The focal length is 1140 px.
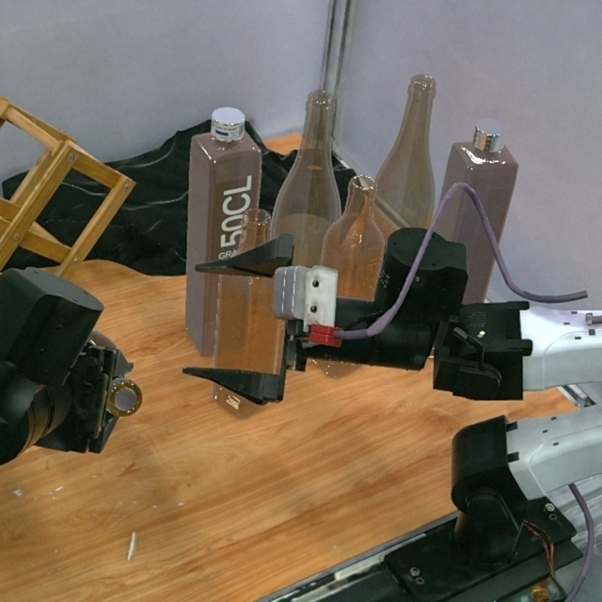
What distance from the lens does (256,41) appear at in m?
1.627

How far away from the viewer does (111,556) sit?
3.668 ft

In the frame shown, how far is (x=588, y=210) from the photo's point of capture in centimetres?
133.6

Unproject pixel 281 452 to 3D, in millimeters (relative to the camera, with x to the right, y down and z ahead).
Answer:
(-21, 166, 1241)

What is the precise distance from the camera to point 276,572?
44.14 inches

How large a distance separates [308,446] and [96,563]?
0.888 ft

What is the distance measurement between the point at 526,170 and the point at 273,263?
0.549m

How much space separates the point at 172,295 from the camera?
1.423 m

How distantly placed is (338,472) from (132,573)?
0.251 meters

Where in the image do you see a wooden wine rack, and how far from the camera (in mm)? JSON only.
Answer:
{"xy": [28, 199], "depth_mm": 1223}

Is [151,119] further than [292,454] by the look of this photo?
Yes

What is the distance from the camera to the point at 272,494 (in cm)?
119.6

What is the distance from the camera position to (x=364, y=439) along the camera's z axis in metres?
1.267

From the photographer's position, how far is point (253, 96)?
5.530 ft

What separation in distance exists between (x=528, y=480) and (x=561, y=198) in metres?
0.446

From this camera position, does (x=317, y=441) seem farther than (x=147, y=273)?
No

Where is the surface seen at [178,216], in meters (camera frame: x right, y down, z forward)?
(-0.164, -0.112, 1.516)

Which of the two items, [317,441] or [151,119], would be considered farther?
[151,119]
